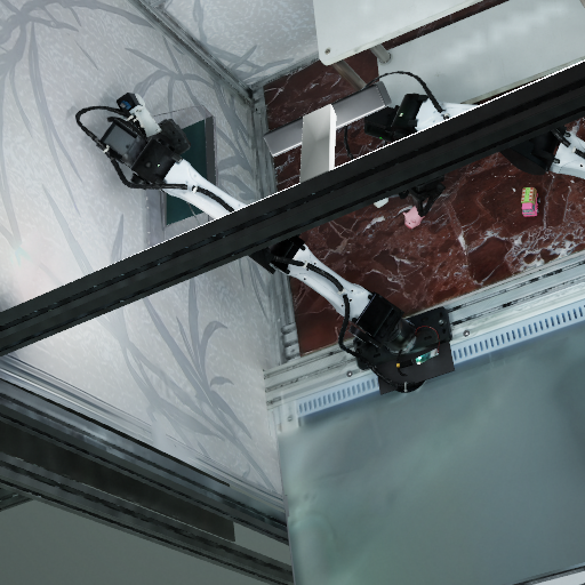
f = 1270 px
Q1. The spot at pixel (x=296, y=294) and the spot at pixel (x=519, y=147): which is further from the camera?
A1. The spot at pixel (x=296, y=294) is the more distant one.

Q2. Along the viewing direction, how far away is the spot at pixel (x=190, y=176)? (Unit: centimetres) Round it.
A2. 218cm.

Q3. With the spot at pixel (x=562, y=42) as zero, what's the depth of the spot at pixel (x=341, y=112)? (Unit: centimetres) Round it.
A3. Something like -91cm.

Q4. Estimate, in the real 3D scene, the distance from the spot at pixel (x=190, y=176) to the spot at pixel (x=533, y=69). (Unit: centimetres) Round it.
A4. I get 75cm.

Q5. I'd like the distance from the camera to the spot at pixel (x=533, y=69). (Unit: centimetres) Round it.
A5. Estimated at 248cm.

